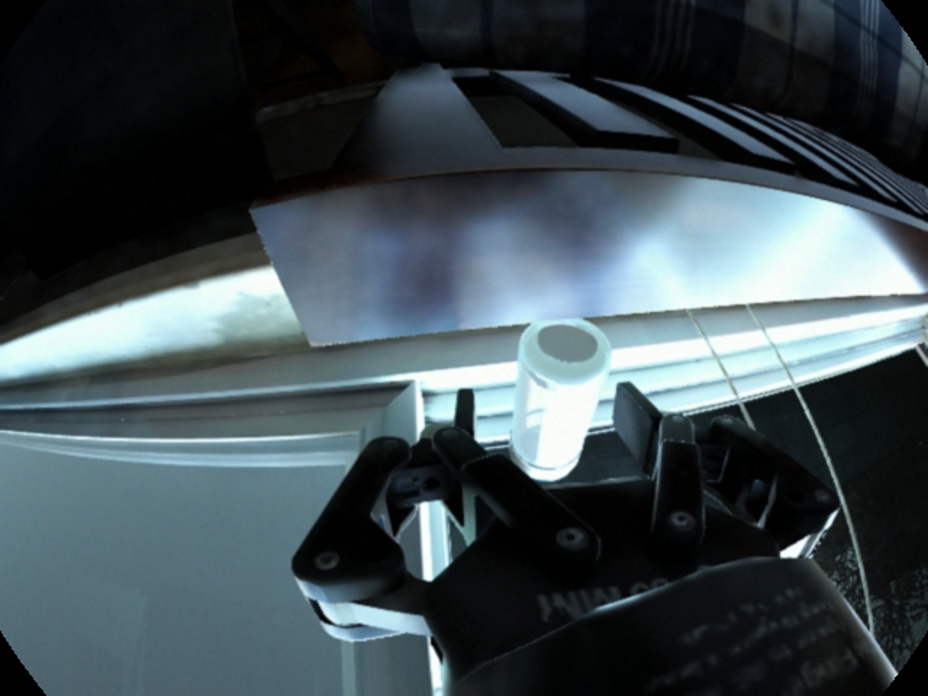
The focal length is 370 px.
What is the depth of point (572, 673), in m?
0.029
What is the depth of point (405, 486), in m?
0.110
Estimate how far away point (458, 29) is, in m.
0.241
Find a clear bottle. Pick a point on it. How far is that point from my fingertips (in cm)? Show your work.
Where the fingertips would meet: at (543, 400), depth ≈ 16.7 cm
Clear bottle: at (566, 399), depth ≈ 15.4 cm
Ahead = object depth - fingertip depth = 15.4 - 16.7 = -1.3 cm
Right of the fingertips ≈ 0.7 cm
Down from the fingertips ≈ -0.2 cm
Total distance = √(ahead² + right² + down²) = √((-1.3)² + 0.7² + (-0.2)²) = 1.5 cm
